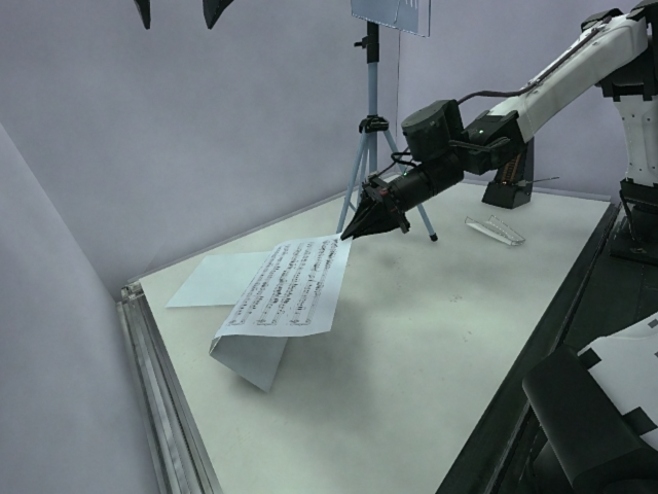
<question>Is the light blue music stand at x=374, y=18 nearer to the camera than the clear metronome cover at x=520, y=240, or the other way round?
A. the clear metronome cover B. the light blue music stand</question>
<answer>B. the light blue music stand</answer>
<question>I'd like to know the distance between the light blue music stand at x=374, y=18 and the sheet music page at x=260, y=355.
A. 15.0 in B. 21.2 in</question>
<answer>B. 21.2 in</answer>
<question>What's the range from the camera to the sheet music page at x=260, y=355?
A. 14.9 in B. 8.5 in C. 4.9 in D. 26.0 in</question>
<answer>A. 14.9 in</answer>
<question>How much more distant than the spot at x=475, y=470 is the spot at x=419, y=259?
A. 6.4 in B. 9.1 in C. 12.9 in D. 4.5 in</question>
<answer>C. 12.9 in</answer>
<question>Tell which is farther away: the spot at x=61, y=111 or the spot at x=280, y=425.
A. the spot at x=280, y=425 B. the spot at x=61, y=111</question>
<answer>B. the spot at x=61, y=111</answer>
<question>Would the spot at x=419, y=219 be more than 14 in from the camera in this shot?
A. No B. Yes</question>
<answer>B. Yes</answer>
